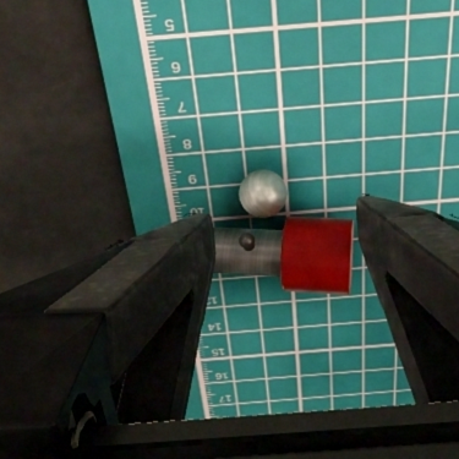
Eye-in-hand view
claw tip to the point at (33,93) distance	2.6 inches
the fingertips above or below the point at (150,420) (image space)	above
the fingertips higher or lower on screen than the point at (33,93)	lower
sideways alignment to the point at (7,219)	left 2.8 inches
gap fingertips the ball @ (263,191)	0.5 inches
